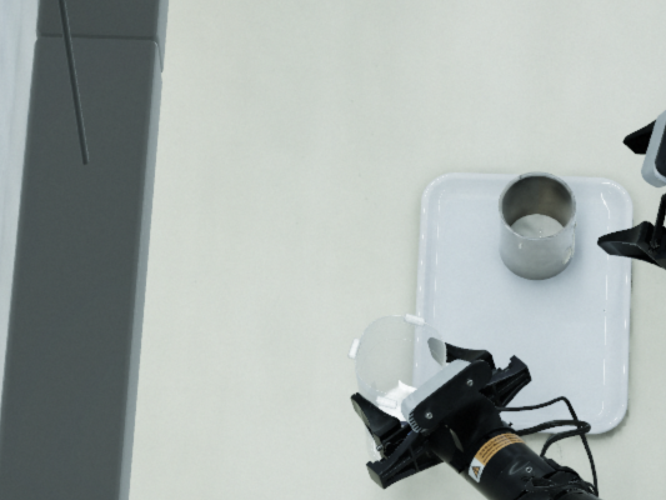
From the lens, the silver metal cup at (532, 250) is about 4.7 m away.
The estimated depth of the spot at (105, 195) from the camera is 2.7 m.
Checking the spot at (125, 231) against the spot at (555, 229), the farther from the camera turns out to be the spot at (555, 229).
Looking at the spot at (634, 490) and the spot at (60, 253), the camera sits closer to the spot at (60, 253).
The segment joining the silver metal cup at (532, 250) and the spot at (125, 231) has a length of 2.0 m.
